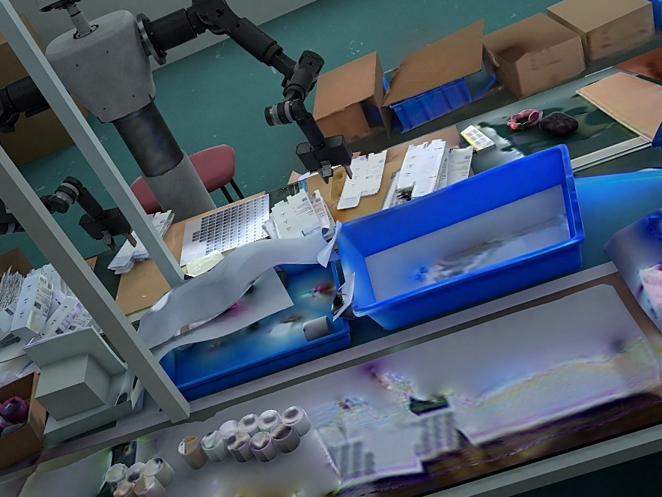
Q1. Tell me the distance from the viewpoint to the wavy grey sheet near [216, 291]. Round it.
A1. around 7 ft

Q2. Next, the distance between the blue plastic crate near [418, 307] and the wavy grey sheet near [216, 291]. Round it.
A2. around 2 ft

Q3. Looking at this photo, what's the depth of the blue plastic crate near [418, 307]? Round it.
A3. around 6 ft

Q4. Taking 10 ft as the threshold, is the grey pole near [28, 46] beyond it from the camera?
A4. no

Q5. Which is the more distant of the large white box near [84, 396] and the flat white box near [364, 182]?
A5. the flat white box

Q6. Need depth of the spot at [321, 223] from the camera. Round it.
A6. around 8 ft

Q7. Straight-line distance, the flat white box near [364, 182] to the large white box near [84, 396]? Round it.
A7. around 3 ft

